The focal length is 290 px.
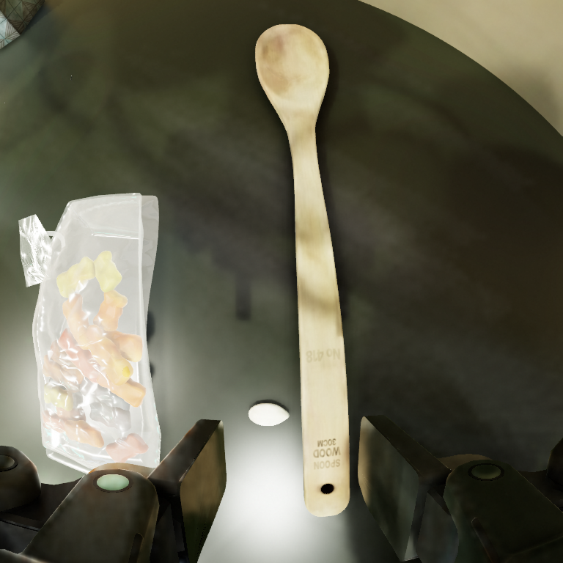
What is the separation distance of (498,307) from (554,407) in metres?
0.102

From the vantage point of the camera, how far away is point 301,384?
0.124 m

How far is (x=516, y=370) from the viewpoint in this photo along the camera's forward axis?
5.21 inches

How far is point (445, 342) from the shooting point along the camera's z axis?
0.135 m

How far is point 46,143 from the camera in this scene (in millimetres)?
151

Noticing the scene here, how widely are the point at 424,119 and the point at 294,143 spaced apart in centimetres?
9.4

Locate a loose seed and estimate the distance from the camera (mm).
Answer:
(259, 413), 127 mm

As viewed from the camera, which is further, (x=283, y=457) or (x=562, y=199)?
(x=562, y=199)

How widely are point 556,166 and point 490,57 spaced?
110 millimetres

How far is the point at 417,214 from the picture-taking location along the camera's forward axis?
144 mm

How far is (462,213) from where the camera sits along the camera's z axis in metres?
0.144

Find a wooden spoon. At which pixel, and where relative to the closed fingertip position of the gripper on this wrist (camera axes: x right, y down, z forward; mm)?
(295, 52), offset (6, -198, 79)

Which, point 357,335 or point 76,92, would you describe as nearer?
point 357,335

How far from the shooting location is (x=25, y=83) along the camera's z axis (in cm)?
16.3

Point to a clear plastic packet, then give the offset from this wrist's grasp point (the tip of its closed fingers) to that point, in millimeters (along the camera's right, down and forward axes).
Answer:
(109,407), offset (-79, 9, 34)

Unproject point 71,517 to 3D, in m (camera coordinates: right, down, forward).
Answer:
(-0.023, 0.026, 0.018)

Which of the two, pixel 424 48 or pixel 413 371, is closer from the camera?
pixel 413 371

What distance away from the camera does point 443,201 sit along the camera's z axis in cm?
14.5

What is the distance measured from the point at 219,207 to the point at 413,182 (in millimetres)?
108

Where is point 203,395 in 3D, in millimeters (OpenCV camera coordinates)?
(-38, 55, 131)
